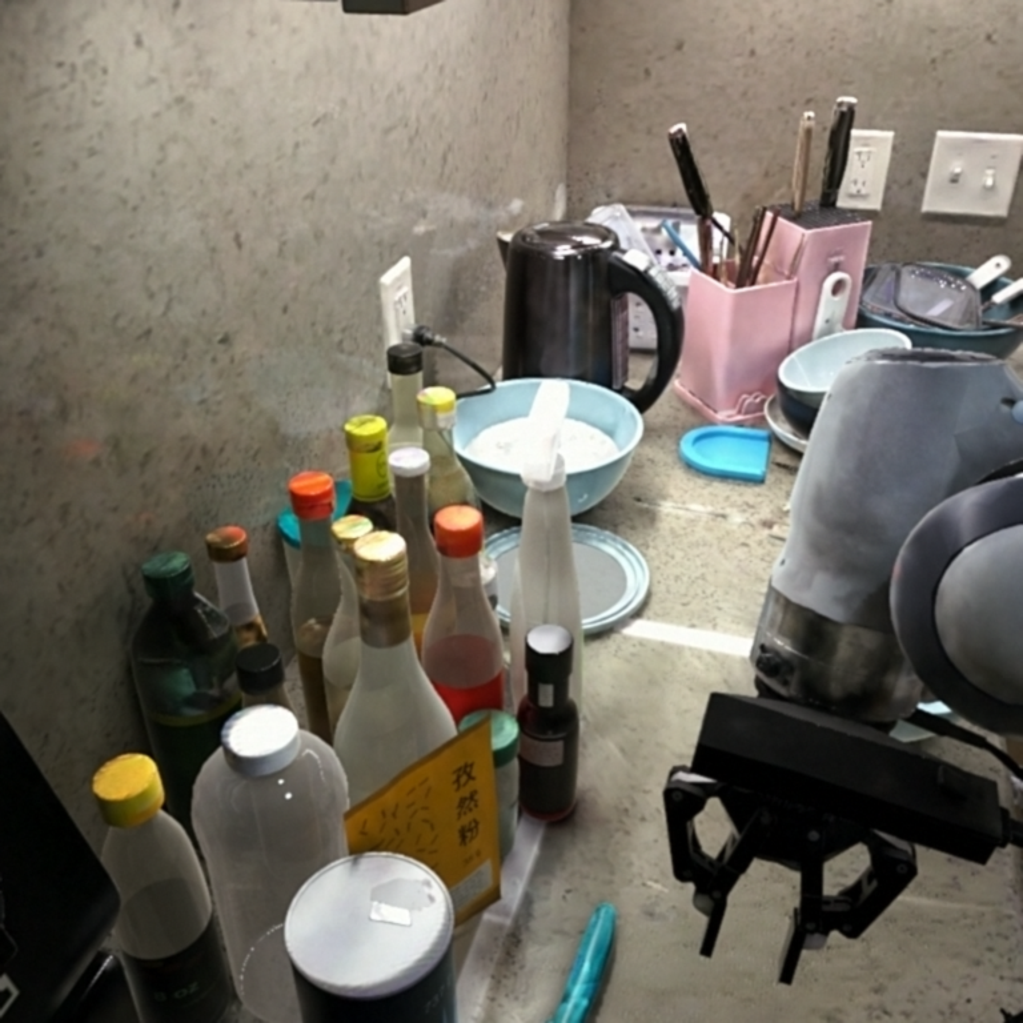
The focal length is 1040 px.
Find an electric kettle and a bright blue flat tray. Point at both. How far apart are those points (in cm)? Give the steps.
Electric kettle: at (588, 297), depth ~ 115.6 cm
Bright blue flat tray: at (718, 456), depth ~ 123.2 cm
Offset in the image plane ~ 23.5 cm
Depth offset = 123.2 - 115.6 = 7.6 cm
Straight-line distance = sqrt(offset in the image plane**2 + depth offset**2) = sqrt(23.5**2 + 7.6**2) = 24.7 cm
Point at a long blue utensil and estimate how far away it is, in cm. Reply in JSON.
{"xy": [577, 1001], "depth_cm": 64.1}
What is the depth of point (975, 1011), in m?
0.65
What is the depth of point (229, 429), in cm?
77.0
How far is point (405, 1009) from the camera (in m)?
0.52
